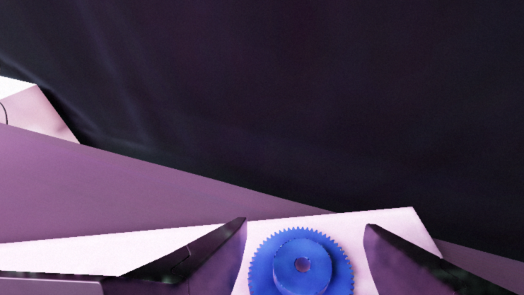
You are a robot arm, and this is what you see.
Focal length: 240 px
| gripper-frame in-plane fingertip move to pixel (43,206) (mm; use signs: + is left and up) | 196, -20 |
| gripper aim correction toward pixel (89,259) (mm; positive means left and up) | 133, -38 |
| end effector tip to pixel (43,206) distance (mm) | 209 |
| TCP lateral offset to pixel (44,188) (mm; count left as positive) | 208 |
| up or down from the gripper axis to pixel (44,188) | down |
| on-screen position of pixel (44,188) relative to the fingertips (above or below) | above |
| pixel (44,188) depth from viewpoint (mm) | 195 |
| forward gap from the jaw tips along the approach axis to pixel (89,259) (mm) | 30 |
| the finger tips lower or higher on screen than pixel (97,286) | higher |
